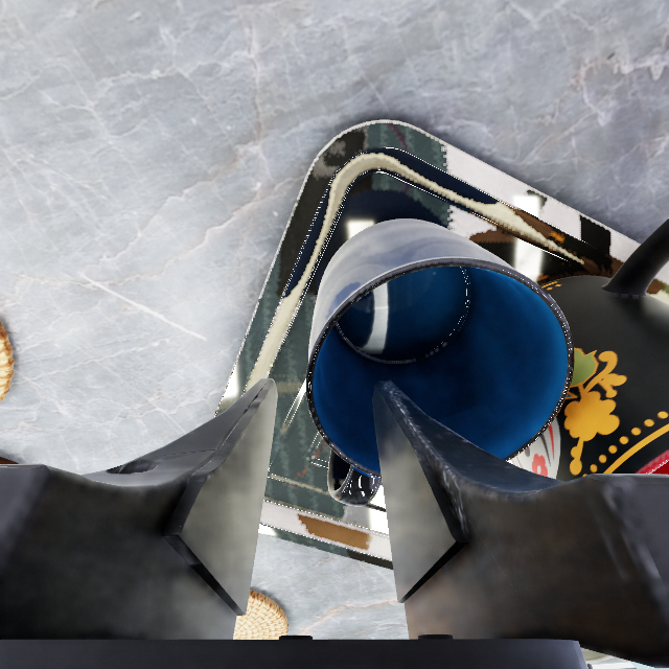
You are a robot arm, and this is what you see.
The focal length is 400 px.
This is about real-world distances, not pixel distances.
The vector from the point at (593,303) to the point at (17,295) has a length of 11.0 inches.
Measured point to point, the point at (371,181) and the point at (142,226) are 4.4 inches apart.
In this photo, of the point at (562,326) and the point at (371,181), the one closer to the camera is the point at (562,326).
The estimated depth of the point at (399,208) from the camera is 7.6 inches.
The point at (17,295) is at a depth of 8.3 inches.
